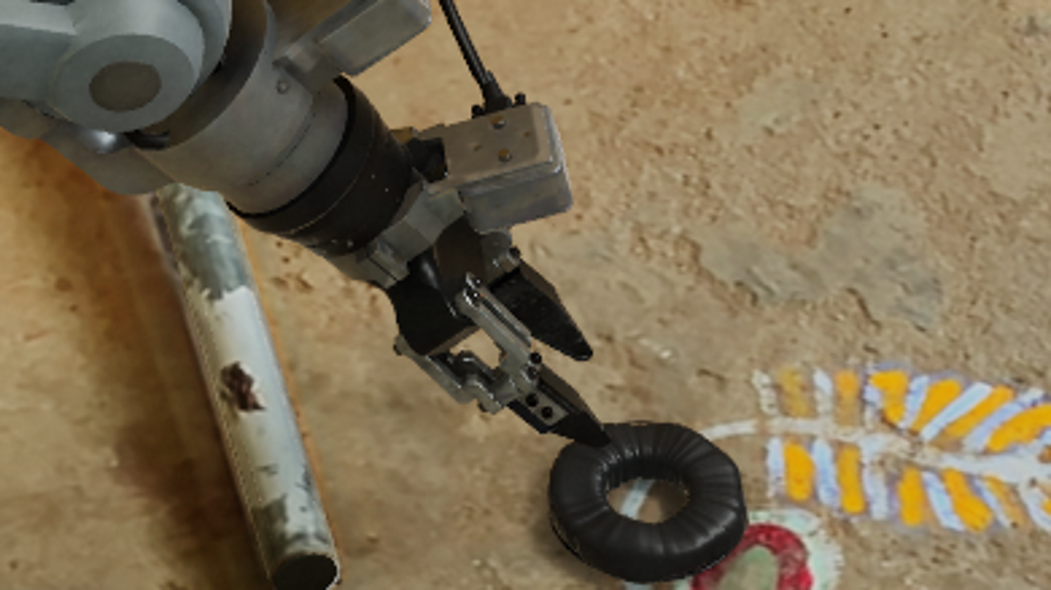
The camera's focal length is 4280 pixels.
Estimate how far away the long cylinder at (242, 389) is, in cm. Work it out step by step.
Physical size: about 3.1 cm
Edge pixels: (215, 397), (285, 377)
Apparent size = sqrt((285 - 215)^2 + (397 - 377)^2) = 73 px
Depth = focal length * physical size / apparent size = 4280 * 3.1 / 73 = 181.8 cm
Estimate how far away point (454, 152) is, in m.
1.69
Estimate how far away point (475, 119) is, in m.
1.70
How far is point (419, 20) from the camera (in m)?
1.61
